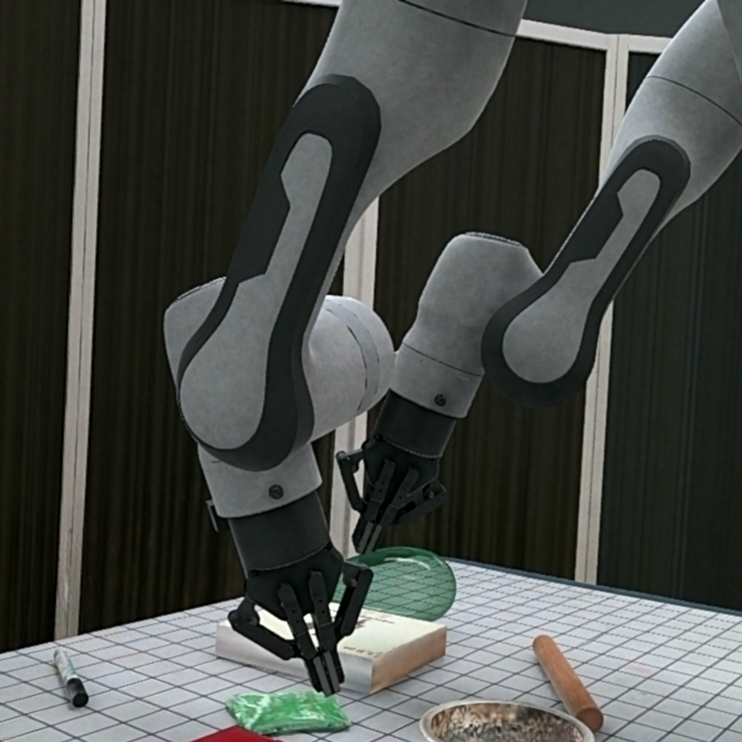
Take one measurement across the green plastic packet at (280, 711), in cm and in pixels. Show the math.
Real size ≈ 9.5 cm
Endpoints: (235, 714), (340, 709)
Apparent size = √((340 - 235)² + (714 - 709)²) = 105 px
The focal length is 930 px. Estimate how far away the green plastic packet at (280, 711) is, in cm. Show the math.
Distance = focal length · real size / apparent size = 930 · 9.5 / 105 = 84.1 cm
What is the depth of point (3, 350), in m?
1.45
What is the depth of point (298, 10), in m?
1.70
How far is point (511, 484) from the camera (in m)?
1.85
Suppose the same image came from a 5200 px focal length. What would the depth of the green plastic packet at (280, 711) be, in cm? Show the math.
Distance = focal length · real size / apparent size = 5200 · 9.5 / 105 = 470.5 cm
